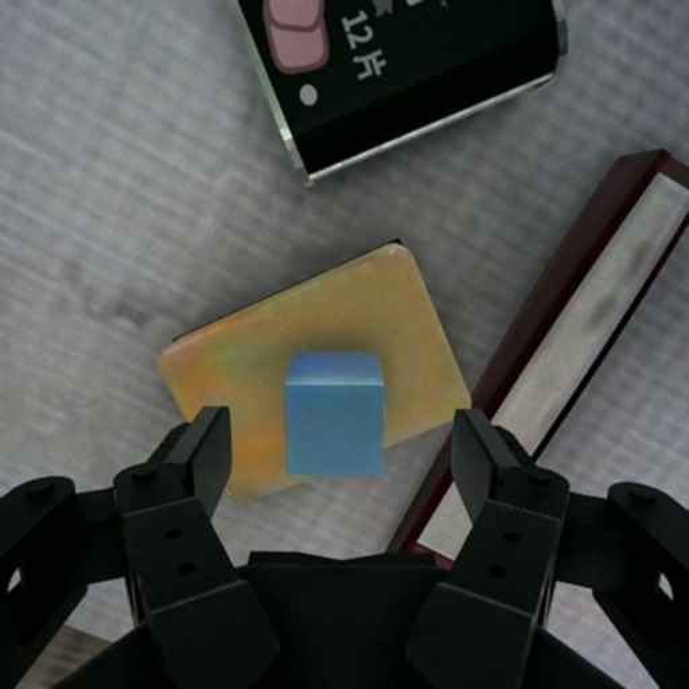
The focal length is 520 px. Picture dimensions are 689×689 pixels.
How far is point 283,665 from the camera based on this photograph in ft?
0.210

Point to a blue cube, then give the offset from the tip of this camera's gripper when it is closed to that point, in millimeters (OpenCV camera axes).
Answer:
(351,427), offset (3, -1, 14)

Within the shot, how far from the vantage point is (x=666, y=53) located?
0.204 m

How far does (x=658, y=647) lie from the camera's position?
9.1cm

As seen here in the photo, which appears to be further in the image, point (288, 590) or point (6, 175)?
point (6, 175)

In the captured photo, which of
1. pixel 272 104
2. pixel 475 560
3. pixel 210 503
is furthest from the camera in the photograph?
pixel 272 104

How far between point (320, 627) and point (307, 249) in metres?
0.170

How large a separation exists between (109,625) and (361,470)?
0.189 metres

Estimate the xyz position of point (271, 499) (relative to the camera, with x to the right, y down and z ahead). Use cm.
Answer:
(-3.5, 7.5, 25.1)

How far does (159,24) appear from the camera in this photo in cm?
19.9

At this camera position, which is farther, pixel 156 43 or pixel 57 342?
pixel 57 342

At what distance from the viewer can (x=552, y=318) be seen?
205 mm

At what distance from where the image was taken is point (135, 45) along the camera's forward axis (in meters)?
0.201

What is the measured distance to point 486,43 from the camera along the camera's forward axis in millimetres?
159

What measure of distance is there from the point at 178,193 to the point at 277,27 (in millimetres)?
83

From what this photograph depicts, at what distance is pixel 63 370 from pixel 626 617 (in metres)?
0.228

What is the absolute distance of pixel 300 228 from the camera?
0.219 metres

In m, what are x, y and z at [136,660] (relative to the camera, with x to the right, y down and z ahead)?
(-0.026, 0.040, 0.066)

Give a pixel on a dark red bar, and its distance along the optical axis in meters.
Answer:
(643, 225), 0.192 meters
